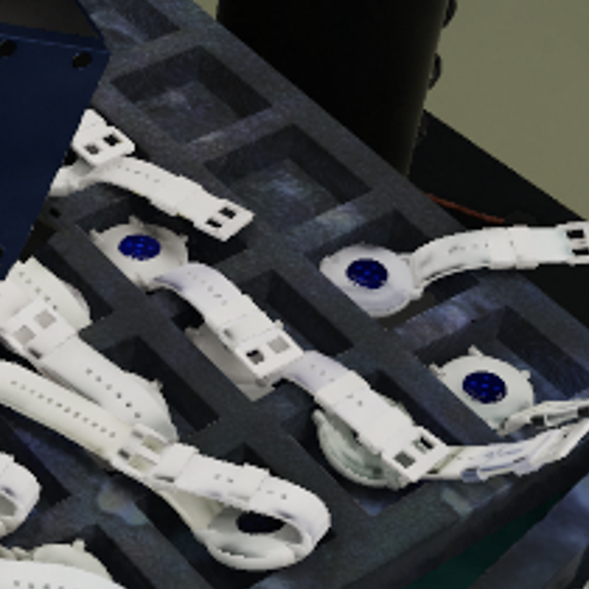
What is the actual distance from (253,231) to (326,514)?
17.8 cm

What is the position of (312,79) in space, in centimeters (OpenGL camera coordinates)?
(1.2, 14.4, -122.4)

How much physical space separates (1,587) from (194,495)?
9.4 centimetres

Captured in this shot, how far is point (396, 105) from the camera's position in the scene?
1260mm

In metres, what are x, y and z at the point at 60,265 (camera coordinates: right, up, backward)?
(-0.107, 0.013, -0.813)

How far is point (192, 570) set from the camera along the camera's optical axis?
27.22 inches

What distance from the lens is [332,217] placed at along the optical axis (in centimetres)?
85.0

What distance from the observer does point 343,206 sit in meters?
0.857

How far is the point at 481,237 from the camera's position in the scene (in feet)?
2.755

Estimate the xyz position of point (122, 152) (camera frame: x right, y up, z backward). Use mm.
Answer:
(-82, 67, -854)

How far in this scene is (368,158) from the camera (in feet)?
2.902

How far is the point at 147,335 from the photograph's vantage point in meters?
0.779

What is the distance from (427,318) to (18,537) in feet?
0.725

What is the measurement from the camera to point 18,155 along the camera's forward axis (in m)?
0.490

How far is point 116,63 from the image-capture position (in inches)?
36.02
